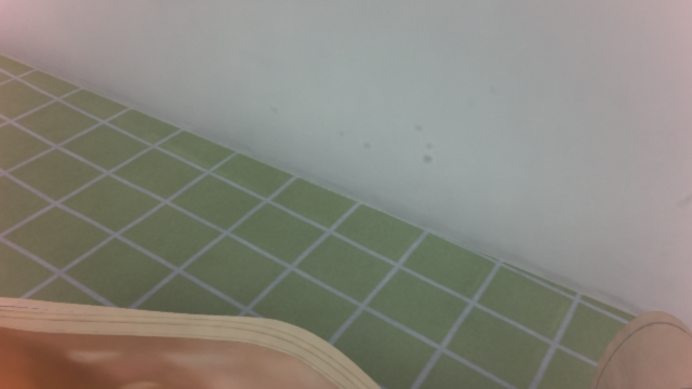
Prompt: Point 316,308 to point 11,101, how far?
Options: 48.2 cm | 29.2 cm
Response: 29.2 cm

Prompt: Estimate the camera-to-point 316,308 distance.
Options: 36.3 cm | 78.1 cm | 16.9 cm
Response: 36.3 cm

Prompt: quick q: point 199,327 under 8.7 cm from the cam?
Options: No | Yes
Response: No

